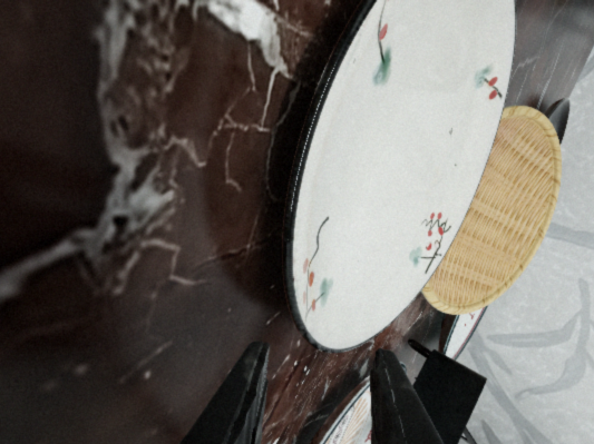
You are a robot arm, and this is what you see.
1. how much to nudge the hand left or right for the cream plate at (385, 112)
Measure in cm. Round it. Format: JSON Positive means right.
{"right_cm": 2}
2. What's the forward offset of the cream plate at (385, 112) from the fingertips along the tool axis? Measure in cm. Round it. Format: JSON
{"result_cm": 10}
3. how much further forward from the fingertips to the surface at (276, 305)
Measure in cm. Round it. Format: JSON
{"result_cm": 6}
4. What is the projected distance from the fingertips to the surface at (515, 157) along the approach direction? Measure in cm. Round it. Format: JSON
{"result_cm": 23}
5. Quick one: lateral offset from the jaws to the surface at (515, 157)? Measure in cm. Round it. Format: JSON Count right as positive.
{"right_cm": 15}
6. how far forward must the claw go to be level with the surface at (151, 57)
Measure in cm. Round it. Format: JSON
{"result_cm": 3}
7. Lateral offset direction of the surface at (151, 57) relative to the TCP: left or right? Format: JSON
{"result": "left"}
